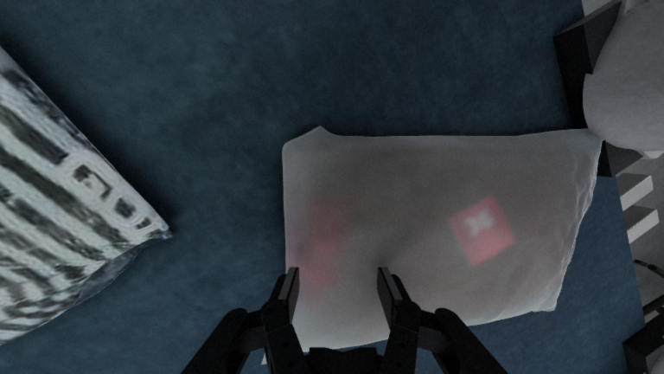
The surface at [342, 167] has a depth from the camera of 16.5cm.
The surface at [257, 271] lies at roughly 21.0cm from the camera.
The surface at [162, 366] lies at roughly 21.3cm from the camera.
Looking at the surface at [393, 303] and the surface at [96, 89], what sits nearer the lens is the surface at [393, 303].
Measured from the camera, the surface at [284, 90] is 18.2cm away.
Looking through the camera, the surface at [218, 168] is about 18.5cm away.
